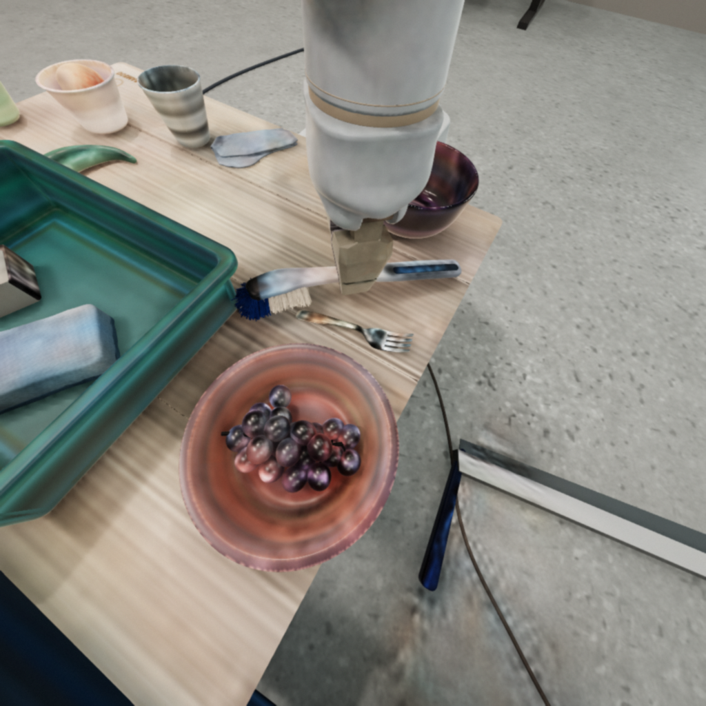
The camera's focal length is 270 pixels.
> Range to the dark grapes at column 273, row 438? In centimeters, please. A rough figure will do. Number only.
21
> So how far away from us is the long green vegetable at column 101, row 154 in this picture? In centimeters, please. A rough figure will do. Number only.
38
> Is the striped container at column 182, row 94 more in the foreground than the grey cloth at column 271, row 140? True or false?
true
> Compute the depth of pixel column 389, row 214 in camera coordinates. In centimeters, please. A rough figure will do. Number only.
18
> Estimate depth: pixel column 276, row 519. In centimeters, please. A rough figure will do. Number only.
21
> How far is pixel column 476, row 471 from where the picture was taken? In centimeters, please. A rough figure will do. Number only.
63
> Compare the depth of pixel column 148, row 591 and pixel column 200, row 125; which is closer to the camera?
pixel column 148, row 591
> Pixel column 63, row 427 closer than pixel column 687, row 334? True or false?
true
